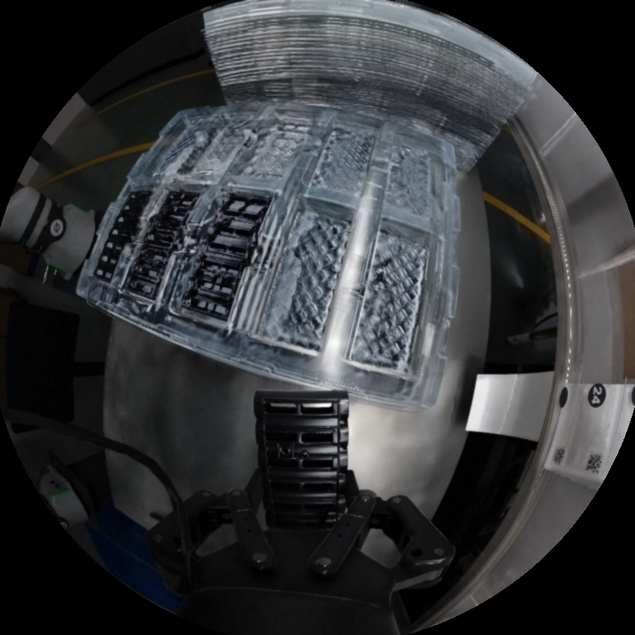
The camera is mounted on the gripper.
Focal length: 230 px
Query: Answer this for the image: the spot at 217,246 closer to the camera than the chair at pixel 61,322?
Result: yep
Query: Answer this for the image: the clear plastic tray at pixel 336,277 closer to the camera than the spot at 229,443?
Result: yep
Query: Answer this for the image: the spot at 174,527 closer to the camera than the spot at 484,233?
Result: yep
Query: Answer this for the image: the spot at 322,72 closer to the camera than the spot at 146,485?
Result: yep
